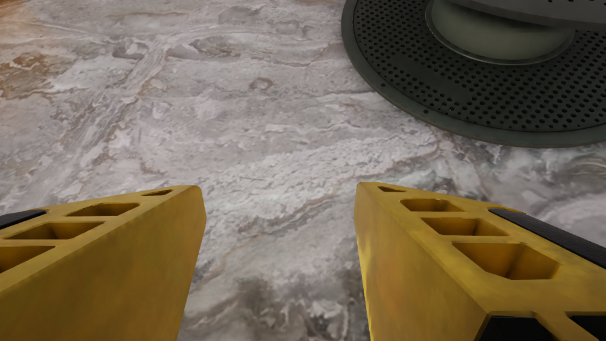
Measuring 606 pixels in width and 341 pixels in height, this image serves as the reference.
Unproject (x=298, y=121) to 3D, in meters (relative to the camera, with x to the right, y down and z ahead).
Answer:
(-0.002, -0.027, 0.173)

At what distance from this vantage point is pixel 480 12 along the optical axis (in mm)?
165

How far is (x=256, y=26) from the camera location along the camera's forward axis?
0.221 meters

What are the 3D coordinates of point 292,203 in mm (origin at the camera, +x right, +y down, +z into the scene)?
(-5, 16, 148)

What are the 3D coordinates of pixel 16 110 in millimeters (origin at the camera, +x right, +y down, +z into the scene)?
(-181, -38, 197)

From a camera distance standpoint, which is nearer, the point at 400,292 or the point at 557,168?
the point at 400,292

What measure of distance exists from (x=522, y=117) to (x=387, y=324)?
0.150 meters

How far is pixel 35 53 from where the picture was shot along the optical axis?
8.89 inches

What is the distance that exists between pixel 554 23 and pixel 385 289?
0.348ft

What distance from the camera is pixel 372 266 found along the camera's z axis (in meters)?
0.072

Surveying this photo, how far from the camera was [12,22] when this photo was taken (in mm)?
249

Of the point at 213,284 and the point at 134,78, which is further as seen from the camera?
the point at 134,78

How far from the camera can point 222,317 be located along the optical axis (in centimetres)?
12.5

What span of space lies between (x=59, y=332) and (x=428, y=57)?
202mm

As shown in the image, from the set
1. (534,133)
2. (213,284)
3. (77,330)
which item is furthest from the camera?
(534,133)

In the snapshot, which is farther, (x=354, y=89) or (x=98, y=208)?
(x=354, y=89)

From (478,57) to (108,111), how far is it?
8.83 inches

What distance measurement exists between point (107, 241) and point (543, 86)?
8.21 inches

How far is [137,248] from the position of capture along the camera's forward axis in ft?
0.188

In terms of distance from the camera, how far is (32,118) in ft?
0.629

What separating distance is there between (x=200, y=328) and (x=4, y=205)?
0.127m

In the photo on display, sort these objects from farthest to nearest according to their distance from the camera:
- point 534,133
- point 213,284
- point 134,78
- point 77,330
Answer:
1. point 134,78
2. point 534,133
3. point 213,284
4. point 77,330

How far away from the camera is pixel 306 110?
0.580 ft
